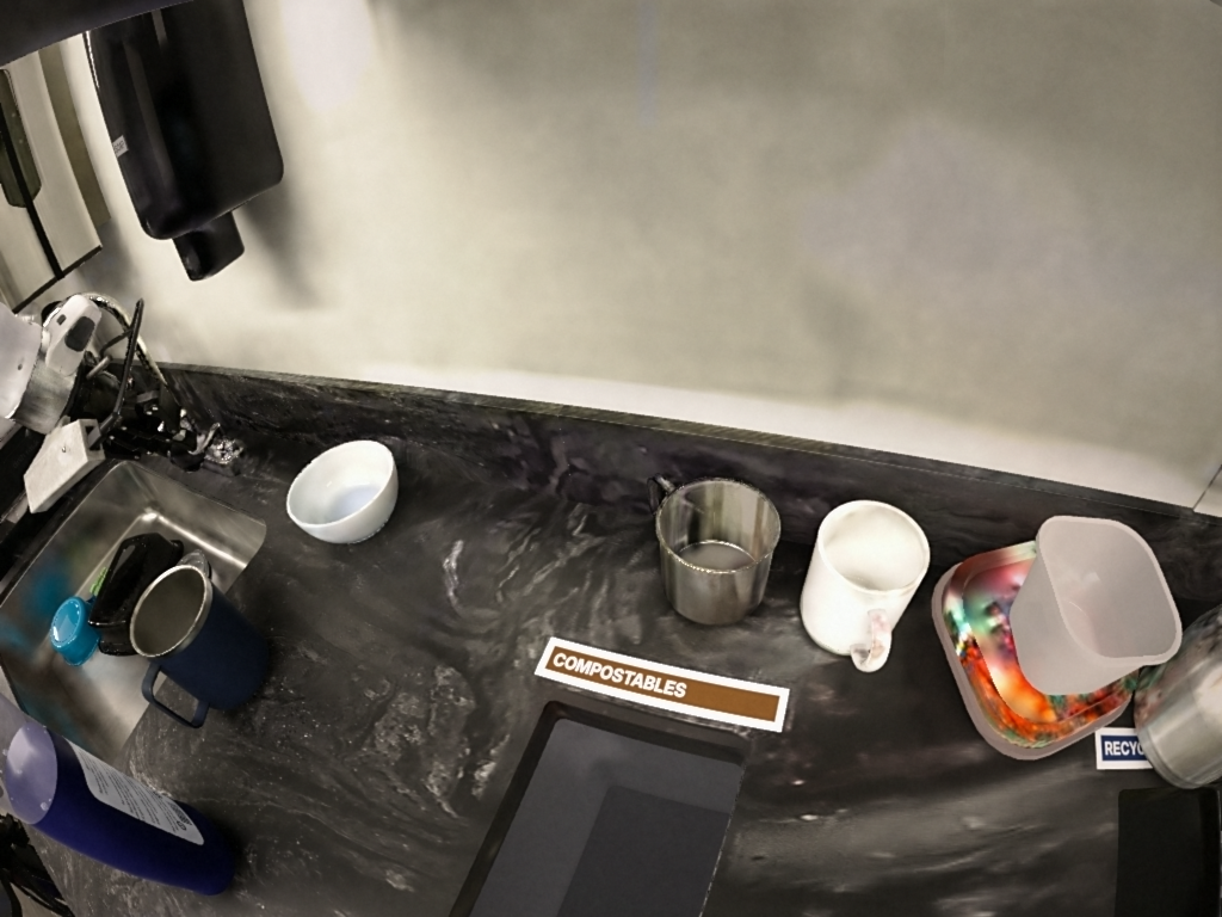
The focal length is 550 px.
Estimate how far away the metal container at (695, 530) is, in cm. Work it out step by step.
Actual span: about 11.1 cm
Opposite edges: (713, 476), (713, 625)
Span in pixels = 625 - 476 = 149 px
Distance = focal length * actual span / span in pixels = 550 * 11.1 / 149 = 41.0 cm
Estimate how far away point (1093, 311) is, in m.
0.24
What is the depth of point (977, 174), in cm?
22.2
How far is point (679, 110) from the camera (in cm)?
26.1
